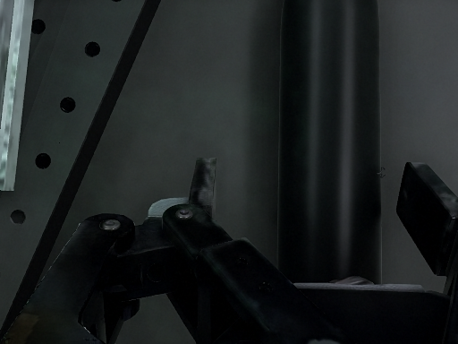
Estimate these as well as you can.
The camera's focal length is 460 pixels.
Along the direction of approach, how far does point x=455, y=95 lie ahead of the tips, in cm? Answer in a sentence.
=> The fingertips would come level with point x=455, y=95 after a forward move of 4 centimeters.
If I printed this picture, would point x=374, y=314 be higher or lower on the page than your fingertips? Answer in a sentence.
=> Point x=374, y=314 is lower in the picture.
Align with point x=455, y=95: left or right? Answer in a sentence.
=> With the gripper as reference, point x=455, y=95 sits to the right.
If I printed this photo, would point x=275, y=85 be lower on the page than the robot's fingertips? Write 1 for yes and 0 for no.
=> 0.
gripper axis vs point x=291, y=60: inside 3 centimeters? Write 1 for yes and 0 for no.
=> 0
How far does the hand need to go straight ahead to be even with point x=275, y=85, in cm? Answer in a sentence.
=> The forward distance from the fingertips along the approach axis to point x=275, y=85 is 4 centimeters.
